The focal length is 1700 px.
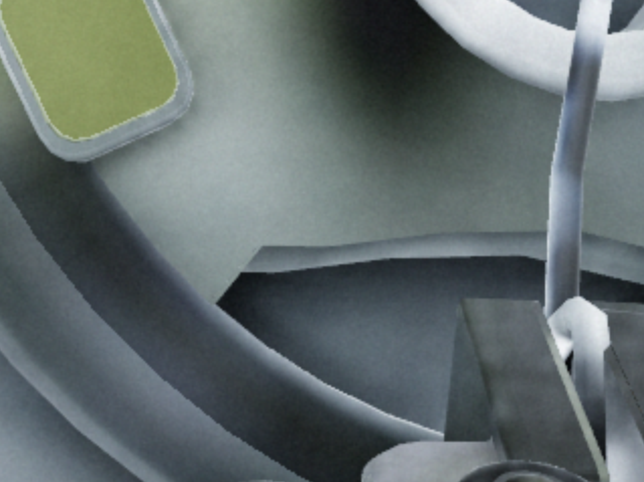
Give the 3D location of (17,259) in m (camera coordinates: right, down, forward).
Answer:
(-0.036, 0.002, 0.197)

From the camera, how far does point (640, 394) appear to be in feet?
0.498

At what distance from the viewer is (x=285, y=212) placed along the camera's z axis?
0.213 meters

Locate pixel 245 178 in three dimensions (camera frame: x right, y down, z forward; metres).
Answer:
(-0.010, -0.008, 0.212)

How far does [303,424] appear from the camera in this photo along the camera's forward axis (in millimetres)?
207

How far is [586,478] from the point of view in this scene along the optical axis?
0.138 m

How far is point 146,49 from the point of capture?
205 millimetres

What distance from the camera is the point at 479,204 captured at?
224 mm

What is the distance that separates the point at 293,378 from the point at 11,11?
0.185ft

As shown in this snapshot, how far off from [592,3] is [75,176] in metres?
0.063

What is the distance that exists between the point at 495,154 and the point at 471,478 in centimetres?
10.1

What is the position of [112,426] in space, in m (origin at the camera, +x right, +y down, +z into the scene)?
(-0.025, 0.022, 0.203)

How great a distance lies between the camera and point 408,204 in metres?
0.220

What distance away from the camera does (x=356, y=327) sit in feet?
0.783

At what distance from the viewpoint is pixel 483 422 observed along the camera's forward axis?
15.3 cm
